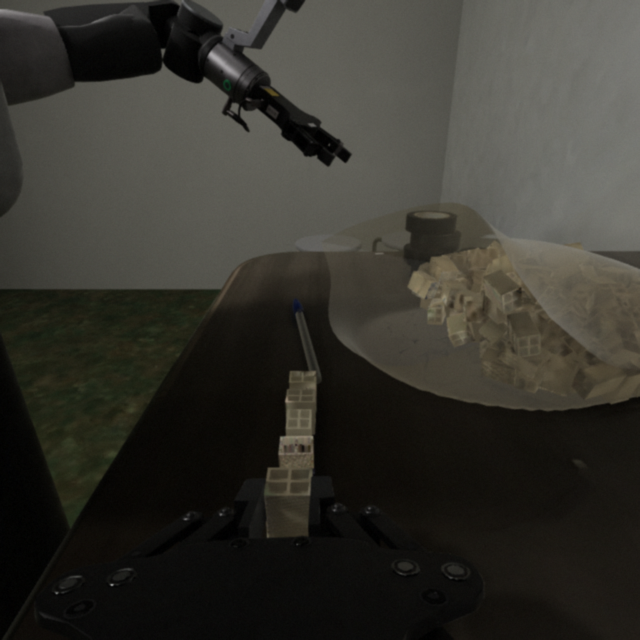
(1) Is the spot at pixel (x=189, y=582) or is the blue capped clear pen at (x=305, y=344) the farther one from the camera?
Solution: the blue capped clear pen at (x=305, y=344)
(2) Along the viewing direction, how far away is the spot at pixel (x=233, y=569)?
Solution: approx. 90 millimeters
(3) Less than 300 millimeters from the camera: is that where the spot at pixel (x=225, y=512) is?
Solution: yes
(4) What depth does the camera see the spot at pixel (x=229, y=63) at?
Solution: approx. 566 millimeters
